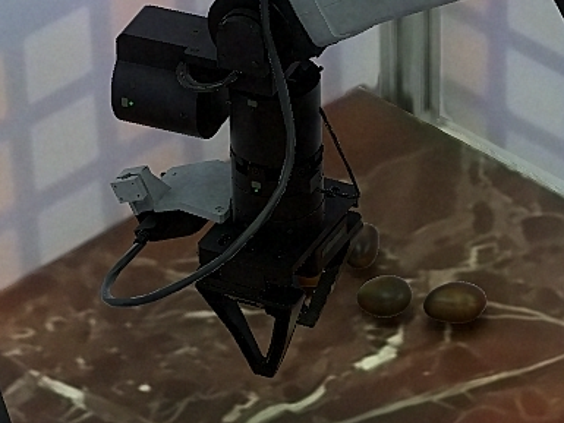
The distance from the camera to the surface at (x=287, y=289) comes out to 348 cm.
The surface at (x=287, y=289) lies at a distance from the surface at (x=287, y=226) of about 4 cm.
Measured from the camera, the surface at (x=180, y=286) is 336 cm away.
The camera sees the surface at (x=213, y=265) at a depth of 336 cm.
